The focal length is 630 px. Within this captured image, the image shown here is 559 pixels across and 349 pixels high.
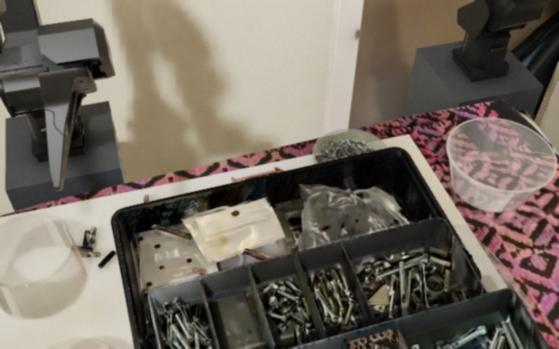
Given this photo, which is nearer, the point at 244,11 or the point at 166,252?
the point at 166,252

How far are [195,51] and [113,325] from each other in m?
0.838

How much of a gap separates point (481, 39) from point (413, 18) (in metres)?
0.551

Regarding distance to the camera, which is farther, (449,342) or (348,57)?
(348,57)

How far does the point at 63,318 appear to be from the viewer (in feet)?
2.061

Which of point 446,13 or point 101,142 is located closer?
point 101,142

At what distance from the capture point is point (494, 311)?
1.710ft

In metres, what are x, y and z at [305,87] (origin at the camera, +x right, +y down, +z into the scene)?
(0.062, -0.209, 1.513)

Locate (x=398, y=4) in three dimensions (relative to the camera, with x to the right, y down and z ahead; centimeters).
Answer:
(26.3, -37.5, 139.0)

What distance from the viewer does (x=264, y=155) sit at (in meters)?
0.806

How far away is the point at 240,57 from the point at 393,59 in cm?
37.2

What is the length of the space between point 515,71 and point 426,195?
1.351ft

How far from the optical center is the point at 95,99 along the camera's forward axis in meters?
1.363

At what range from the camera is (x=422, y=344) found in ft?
1.644

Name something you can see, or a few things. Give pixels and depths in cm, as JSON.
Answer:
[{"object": "clear plastic tub", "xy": [507, 150], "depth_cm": 77.9}, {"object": "clear empty bowl", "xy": [33, 261], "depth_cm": 67.2}]

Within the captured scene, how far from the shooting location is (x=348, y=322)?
0.551 m

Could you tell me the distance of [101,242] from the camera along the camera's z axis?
0.694 metres

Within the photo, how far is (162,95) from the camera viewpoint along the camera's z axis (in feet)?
4.617
